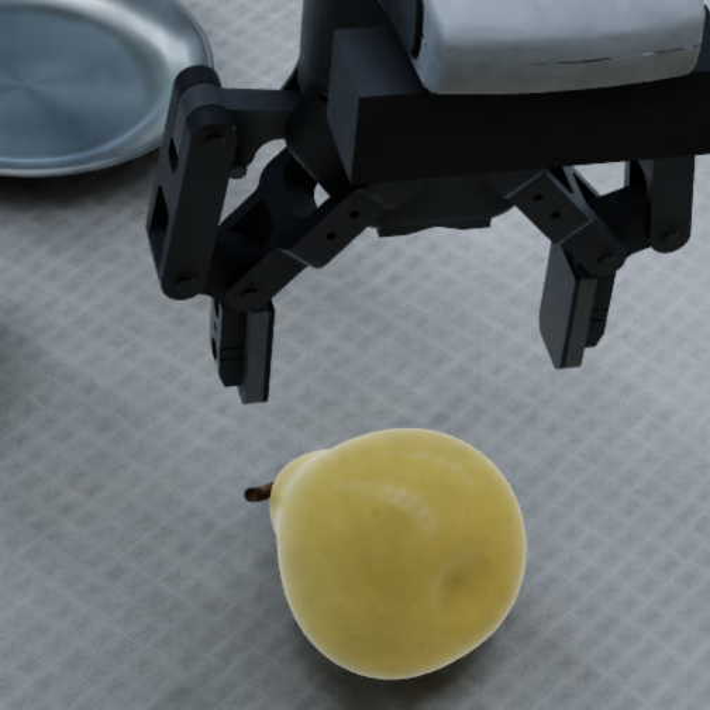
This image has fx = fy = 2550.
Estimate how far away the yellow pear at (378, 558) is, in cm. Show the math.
True span: about 7.4 cm
Edges: (286, 596), (518, 501)
Apparent span = sqrt((518 - 286)^2 + (596 - 501)^2) = 251 px
Depth = focal length * true span / apparent span = 2550 * 7.4 / 251 = 75.2 cm
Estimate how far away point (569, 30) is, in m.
0.553
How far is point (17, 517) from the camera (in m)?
0.804
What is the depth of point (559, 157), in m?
0.588
